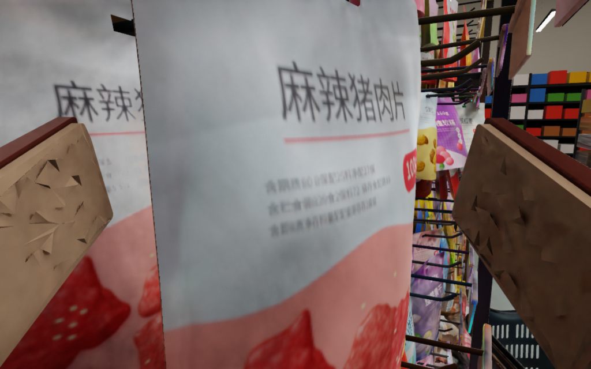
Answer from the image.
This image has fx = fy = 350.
Should the jaws be shifted right to match up with point (x=391, y=196)?
A. Yes
B. No
-> A
tcp to point (x=106, y=139) along the approach axis, how far
A. 14.2 centimeters
B. 1.4 centimeters
C. 3.1 centimeters
D. 6.6 centimeters
-> D
Relative to the gripper, how far over to the left or right is point (x=106, y=139)?
A. 7.3 centimeters left
B. 7.3 centimeters right
-> A
TCP to point (x=285, y=111), side/vertical/depth components? Measure in centimeters.
-> 0.0 centimeters right, 0.5 centimeters up, 2.3 centimeters forward
How far does the hand have to reach forward to get level with point (x=391, y=196)?
A. 4.7 centimeters
B. 7.1 centimeters
C. 2.0 centimeters
D. 3.1 centimeters
-> A
